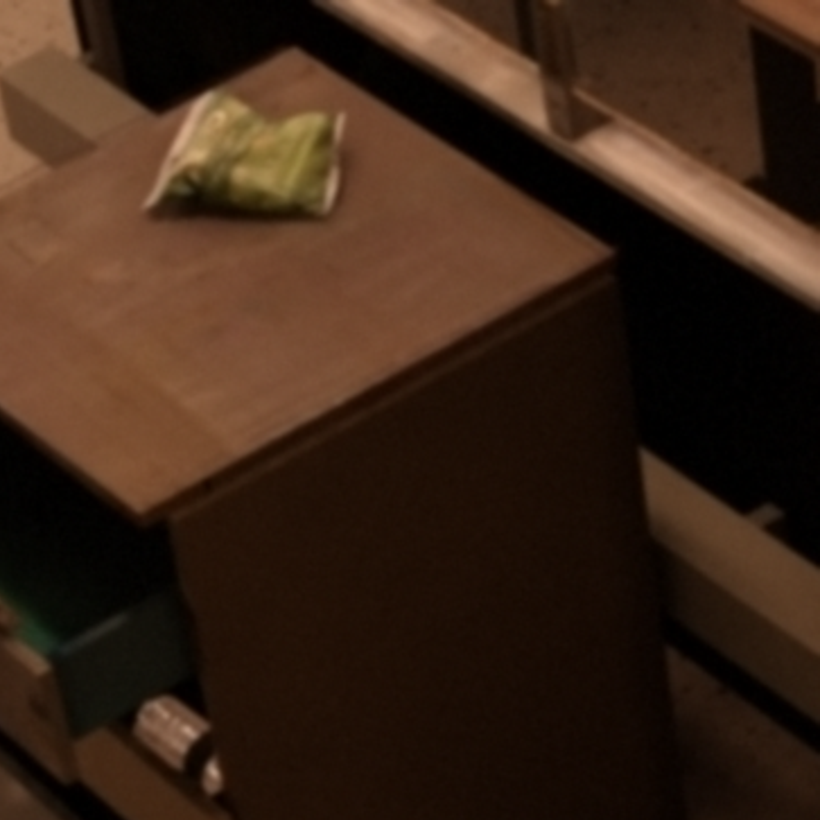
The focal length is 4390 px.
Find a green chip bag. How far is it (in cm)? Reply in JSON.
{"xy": [202, 166], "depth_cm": 480.5}
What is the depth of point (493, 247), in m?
4.668
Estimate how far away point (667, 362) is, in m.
5.002
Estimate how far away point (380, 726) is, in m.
4.724
